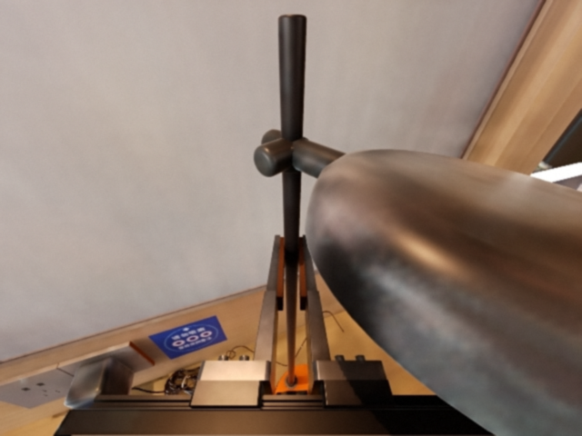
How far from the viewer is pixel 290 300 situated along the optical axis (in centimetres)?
17.5

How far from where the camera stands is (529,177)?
73 mm

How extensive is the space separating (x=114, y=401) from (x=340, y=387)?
79mm

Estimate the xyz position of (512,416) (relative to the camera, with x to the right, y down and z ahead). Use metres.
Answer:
(0.028, 0.025, 0.026)

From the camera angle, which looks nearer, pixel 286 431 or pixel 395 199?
pixel 395 199

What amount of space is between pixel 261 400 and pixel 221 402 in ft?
0.04

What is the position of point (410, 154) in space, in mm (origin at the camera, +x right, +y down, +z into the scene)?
(44, -23, 78)

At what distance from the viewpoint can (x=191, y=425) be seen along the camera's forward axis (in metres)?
0.06

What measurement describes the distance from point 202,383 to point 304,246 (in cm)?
8.6

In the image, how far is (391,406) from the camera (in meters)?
0.07

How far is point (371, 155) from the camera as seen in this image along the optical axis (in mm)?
68

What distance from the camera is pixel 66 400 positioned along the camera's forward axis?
25.6 centimetres

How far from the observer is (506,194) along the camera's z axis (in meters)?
0.05

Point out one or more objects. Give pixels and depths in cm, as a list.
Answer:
- desk lamp [499, 335]: 2.5 cm
- wall socket [57, 374]: 28.6 cm
- coiled cable [178, 391]: 36.8 cm

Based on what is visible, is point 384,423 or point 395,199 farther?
point 384,423

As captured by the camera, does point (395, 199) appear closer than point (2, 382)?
Yes

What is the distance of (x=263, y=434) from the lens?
2.41 inches

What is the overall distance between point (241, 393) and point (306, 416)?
22 millimetres
